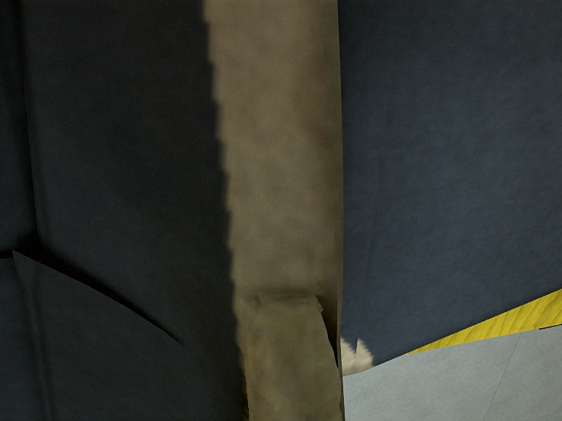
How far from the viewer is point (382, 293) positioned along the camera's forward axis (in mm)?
165

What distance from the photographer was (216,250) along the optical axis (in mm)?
82

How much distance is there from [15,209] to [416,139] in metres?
0.08

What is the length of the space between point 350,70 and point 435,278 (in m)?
0.07

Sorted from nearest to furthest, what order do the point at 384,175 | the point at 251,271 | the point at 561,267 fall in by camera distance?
the point at 251,271, the point at 384,175, the point at 561,267

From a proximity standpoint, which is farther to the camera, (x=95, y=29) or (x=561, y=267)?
(x=561, y=267)

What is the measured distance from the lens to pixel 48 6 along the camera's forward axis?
0.09 meters

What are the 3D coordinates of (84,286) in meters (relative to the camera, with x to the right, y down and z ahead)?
(-0.034, 0.013, 0.107)

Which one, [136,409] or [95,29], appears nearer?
[95,29]

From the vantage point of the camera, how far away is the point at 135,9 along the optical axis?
0.263 feet

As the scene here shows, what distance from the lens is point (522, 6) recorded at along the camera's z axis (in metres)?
0.12

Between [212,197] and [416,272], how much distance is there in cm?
9.5

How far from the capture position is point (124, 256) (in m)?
0.10

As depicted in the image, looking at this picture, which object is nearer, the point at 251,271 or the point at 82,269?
the point at 251,271

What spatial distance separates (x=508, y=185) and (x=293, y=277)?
9.3 centimetres

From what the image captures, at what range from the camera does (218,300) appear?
0.09 metres

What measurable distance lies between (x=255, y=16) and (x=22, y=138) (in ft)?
0.17

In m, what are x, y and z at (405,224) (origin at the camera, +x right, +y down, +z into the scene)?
(0.030, 0.004, 0.151)

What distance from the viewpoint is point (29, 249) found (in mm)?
115

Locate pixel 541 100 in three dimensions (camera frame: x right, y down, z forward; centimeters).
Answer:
(5.9, -2.5, 14.0)

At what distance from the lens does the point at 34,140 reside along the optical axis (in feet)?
0.33

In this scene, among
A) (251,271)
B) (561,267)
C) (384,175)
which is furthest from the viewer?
(561,267)

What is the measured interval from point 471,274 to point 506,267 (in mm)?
11
